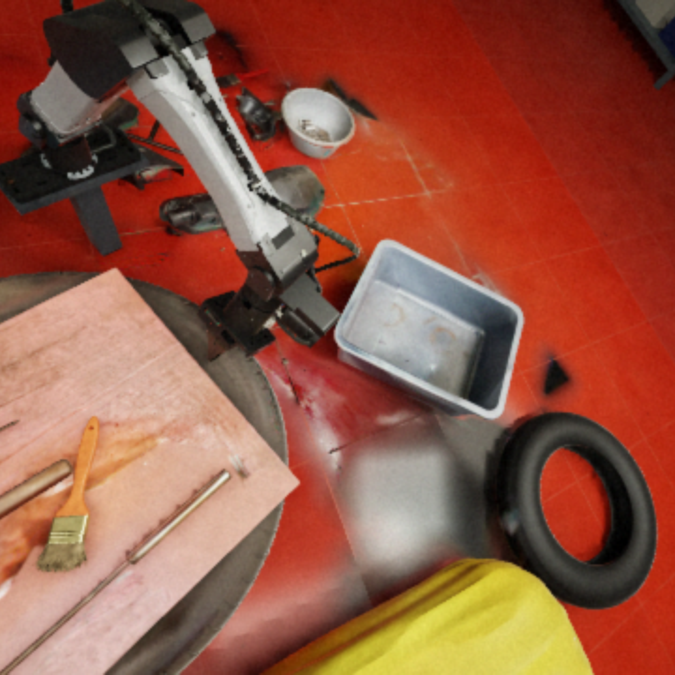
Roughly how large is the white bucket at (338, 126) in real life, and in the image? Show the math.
Physical size: about 19.8 cm
Edge pixels: (287, 94), (339, 146)
Size in pixels = sqrt((339 - 287)^2 + (146 - 94)^2) = 74 px
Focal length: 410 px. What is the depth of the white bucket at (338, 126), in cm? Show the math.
Distance = focal length * physical size / size in pixels = 410 * 19.8 / 74 = 109.7 cm
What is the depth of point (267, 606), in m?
0.729
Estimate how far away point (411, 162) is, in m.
1.279
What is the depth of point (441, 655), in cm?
57.1
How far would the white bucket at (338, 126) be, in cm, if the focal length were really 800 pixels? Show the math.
Distance = focal length * physical size / size in pixels = 800 * 19.8 / 74 = 214.1 cm
